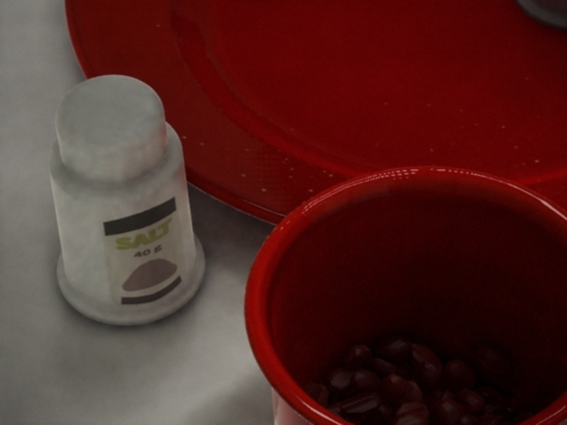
70 centimeters: is pixel [455, 235] farther than that from the camera? (yes/no)
Answer: no
Need to know the nearer one: pixel [156, 149] or pixel [243, 60].
Answer: pixel [156, 149]
Give the depth of the small shaker bottle at [132, 229] relative to the camera. (Unit: centimeters)
Answer: roughly 53.6 centimeters
Could you estimate how far pixel [310, 137] is from the camera (centimeters)?
Answer: roughly 61.1 centimeters
Please tell me the depth of pixel [565, 333] as seen from the camera. (Unit: centimeters)
Answer: roughly 49.4 centimeters
